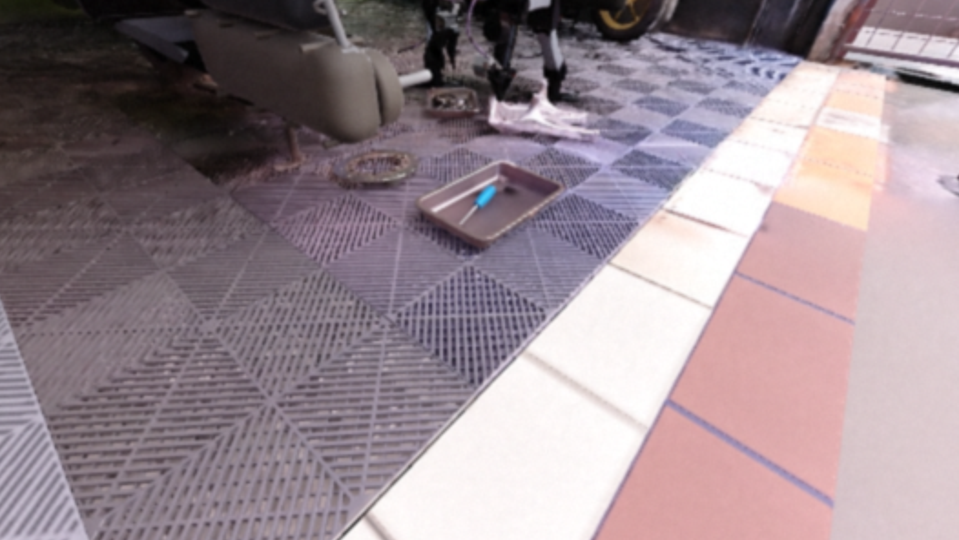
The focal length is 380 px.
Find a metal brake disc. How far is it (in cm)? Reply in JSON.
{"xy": [412, 159], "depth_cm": 105.9}
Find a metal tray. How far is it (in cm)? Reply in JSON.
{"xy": [518, 196], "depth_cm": 96.7}
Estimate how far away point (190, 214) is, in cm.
84.7
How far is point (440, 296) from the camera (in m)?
0.690
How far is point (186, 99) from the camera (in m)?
1.392
